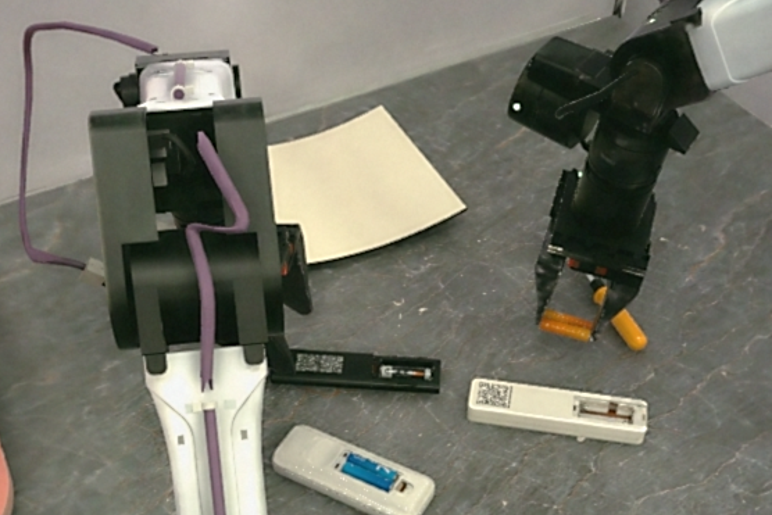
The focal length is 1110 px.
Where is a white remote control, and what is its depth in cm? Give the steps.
Location: (556, 419)
Edge pixels: (469, 399), (646, 423)
Apparent size = sqrt((646 - 469)^2 + (423 - 399)^2) = 179 px
Real size: about 15.0 cm
Distance from the camera = focal length * real size / apparent size = 1110 * 15.0 / 179 = 93.0 cm
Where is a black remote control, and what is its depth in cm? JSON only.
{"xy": [320, 375], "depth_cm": 98.0}
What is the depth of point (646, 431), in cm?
95.3
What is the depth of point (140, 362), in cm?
101.2
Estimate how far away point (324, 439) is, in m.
0.921
